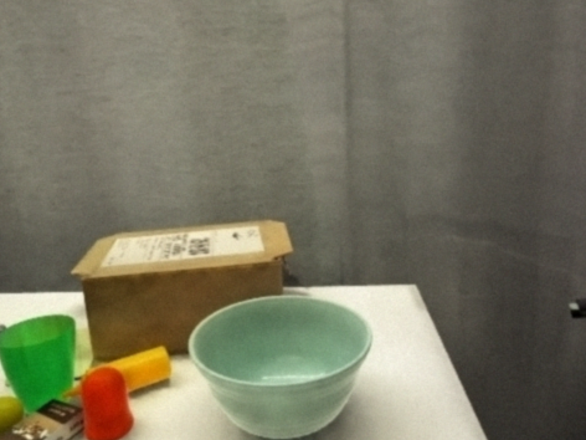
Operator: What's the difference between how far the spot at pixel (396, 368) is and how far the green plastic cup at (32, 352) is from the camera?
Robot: approximately 86 millimeters
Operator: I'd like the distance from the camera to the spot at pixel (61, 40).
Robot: approximately 930 millimeters
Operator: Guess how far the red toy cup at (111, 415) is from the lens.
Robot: approximately 441 millimeters
